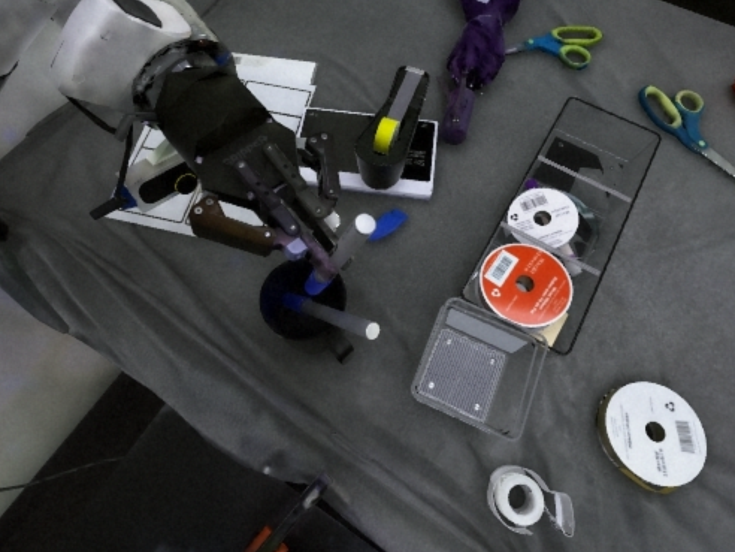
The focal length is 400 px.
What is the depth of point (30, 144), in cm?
57.0
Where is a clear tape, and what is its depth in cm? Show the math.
Pixel: (510, 473)
Edges: (487, 497), (571, 503)
Apparent size = sqrt((571 - 487)**2 + (503 - 497)**2) = 84 px
Physical size ~ 8.2 cm
Distance from the camera = focal length * physical size / apparent size = 400 * 8.2 / 84 = 39.0 cm
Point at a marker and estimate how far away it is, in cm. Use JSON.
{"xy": [360, 225], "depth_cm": 22.9}
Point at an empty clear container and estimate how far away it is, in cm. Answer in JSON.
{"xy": [478, 355], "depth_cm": 43.4}
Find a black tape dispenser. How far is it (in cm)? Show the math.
Pixel: (377, 178)
Edges: (369, 186), (406, 66)
Apparent size = sqrt((406 - 369)**2 + (186 - 66)**2) = 126 px
Physical size ~ 16.3 cm
Distance from the camera = focal length * physical size / apparent size = 400 * 16.3 / 126 = 51.7 cm
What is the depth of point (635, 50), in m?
0.640
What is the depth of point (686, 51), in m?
0.639
